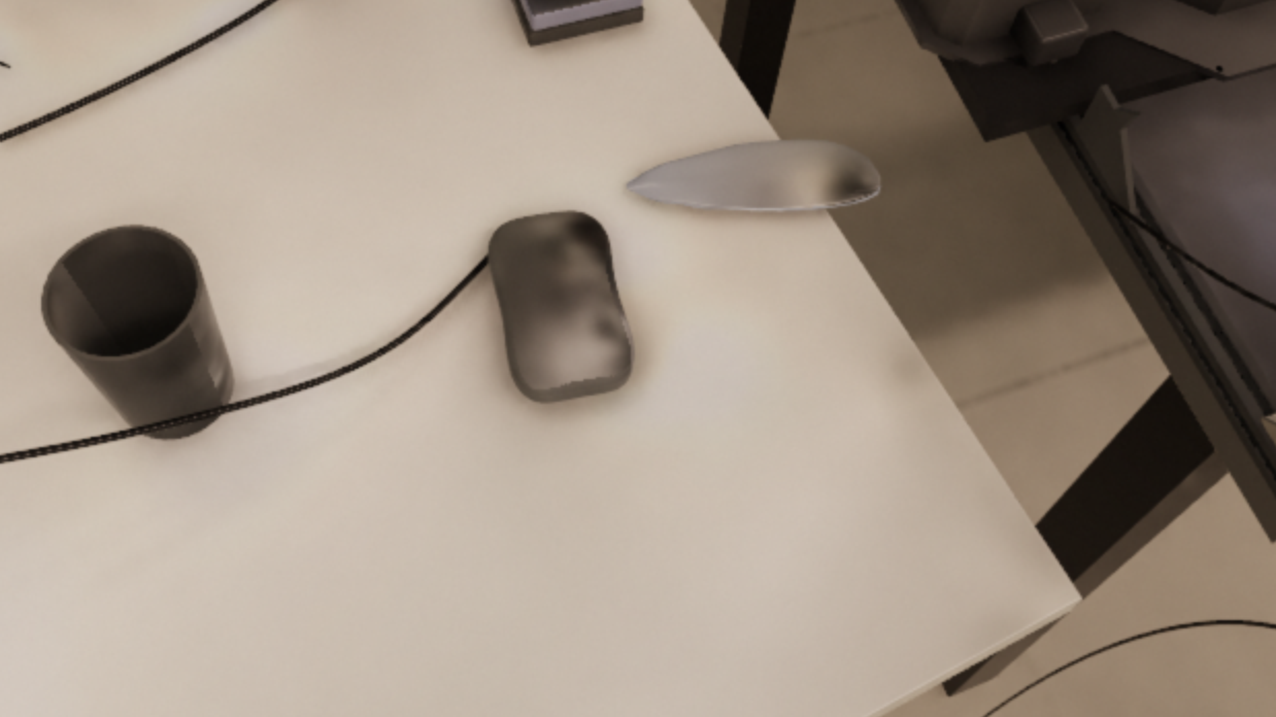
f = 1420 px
Jaw opening for the mouse in cm? Tell me briefly.
Answer:
The mouse measures 5.7 centimetres across.
Give me the depth of the pen cup. (Unit: cm) Tell me briefly.
Answer:
The depth of the pen cup is 62.1 centimetres.
Tell me how far into the scene the mouse sits, measured from the camera. (Unit: cm) Tell me briefly.
Answer:
The camera depth at the mouse is 68.6 centimetres.
Say how far the pen cup near (93,310) is from the mouse near (532,262). (Unit: cm) Use a full sentence.
Answer:
As the crow flies, the pen cup near (93,310) to the mouse near (532,262) is 19.4 centimetres.
